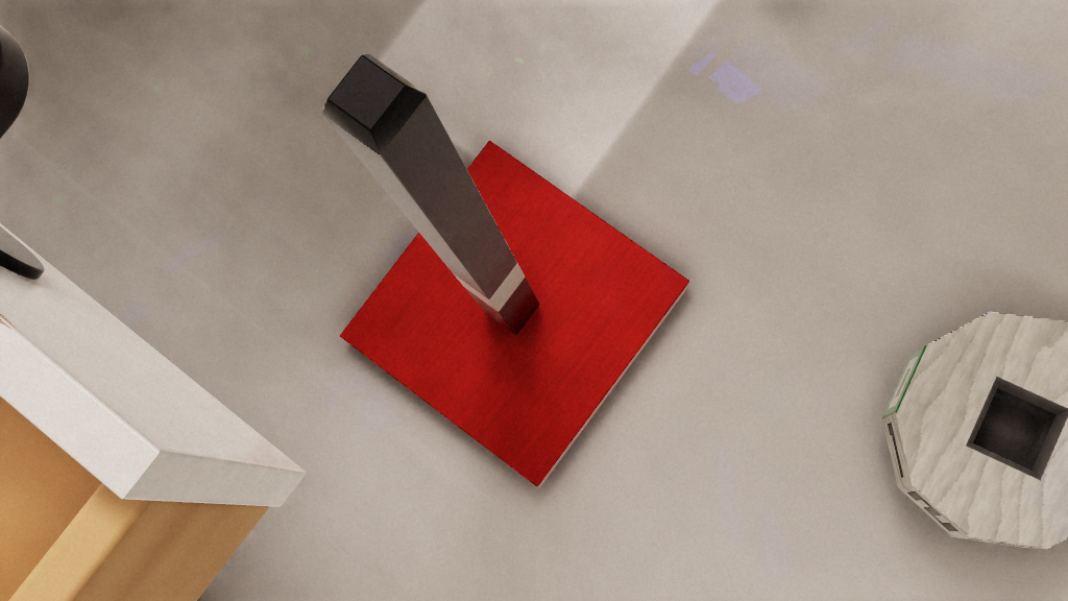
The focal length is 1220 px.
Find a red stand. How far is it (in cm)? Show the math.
Pixel: (509, 330)
Edge pixels: (379, 366), (526, 167)
Size in pixels = √((526 - 379)² + (366 - 167)²) = 247 px
True size ≈ 7.6 cm
Distance from the camera = focal length × true size / size in pixels = 1220 × 7.6 / 247 = 37.5 cm
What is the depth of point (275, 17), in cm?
40.3
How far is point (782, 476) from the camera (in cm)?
36.0
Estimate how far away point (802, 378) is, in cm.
36.5
